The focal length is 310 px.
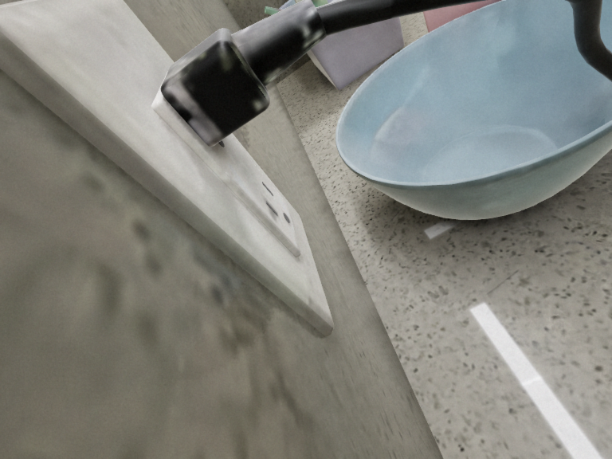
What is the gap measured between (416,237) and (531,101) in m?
0.17

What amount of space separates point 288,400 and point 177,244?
4.2 centimetres

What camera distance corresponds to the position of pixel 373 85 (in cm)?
33.0

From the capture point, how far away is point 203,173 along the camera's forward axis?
8.0 cm

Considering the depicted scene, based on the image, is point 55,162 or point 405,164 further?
point 405,164

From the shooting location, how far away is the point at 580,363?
0.611 ft

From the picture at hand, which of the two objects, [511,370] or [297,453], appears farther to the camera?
[511,370]

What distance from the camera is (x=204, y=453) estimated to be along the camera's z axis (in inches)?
1.73

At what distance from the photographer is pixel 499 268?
24.3cm

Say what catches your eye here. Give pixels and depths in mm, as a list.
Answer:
- wall outlet (99, 96): 57 mm

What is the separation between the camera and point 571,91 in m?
0.27

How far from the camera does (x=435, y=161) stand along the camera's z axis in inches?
13.43

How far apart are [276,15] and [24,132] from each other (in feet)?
0.20

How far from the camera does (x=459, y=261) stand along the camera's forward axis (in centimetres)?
26.2

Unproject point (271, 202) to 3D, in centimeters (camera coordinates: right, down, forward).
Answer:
(-1.3, -1.0, 11.5)

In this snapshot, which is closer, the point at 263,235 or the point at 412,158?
the point at 263,235

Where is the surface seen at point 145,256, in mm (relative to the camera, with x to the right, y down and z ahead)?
(-28, 5, 54)

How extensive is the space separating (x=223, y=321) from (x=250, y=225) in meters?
0.03
